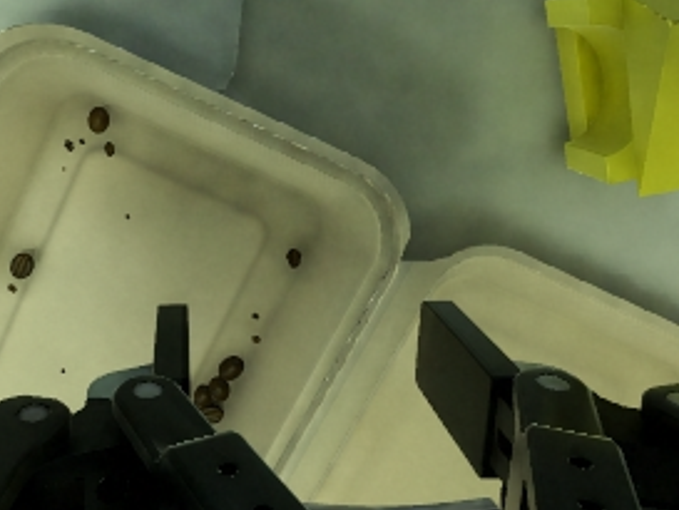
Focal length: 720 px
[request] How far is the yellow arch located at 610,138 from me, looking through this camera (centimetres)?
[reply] The yellow arch located at 610,138 lies at roughly 25.5 cm from the camera.
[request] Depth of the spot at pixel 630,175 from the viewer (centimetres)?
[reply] In camera coordinates, the spot at pixel 630,175 has a depth of 24.8 cm.
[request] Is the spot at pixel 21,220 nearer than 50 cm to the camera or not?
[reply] Yep
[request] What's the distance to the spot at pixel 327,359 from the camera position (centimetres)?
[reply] The range from the camera to the spot at pixel 327,359 is 25.8 cm.
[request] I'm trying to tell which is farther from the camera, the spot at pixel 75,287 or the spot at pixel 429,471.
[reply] As for the spot at pixel 75,287 and the spot at pixel 429,471, the farther away is the spot at pixel 429,471.
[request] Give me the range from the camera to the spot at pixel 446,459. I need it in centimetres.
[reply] The distance between the camera and the spot at pixel 446,459 comes out to 31.3 cm.
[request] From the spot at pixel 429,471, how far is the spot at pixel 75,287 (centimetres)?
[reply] The straight-line distance between the spot at pixel 429,471 and the spot at pixel 75,287 is 16.1 cm.
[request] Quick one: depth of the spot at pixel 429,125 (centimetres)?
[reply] In this image, the depth of the spot at pixel 429,125 is roughly 27.9 cm.
